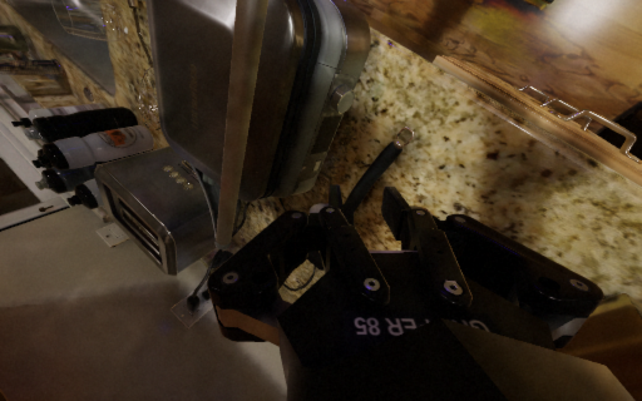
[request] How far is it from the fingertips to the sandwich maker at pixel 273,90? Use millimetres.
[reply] 169 millimetres
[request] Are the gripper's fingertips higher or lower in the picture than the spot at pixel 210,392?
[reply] higher
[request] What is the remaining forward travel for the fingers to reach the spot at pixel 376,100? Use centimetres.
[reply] 20.4 centimetres
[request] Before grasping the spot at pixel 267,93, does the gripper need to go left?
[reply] yes
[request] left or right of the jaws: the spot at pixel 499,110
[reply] right
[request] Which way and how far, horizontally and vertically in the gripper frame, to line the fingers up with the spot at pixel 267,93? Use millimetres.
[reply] left by 89 millimetres; up by 65 millimetres
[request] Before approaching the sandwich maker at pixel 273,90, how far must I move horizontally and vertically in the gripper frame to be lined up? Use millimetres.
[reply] left by 82 millimetres; up by 67 millimetres
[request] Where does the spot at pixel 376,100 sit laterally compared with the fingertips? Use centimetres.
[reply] right by 4.8 centimetres
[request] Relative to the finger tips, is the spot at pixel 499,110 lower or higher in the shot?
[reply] higher
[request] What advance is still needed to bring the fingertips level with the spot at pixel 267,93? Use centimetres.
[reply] 13.3 centimetres
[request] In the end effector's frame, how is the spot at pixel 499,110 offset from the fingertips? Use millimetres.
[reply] right by 173 millimetres; up by 47 millimetres; forward by 131 millimetres
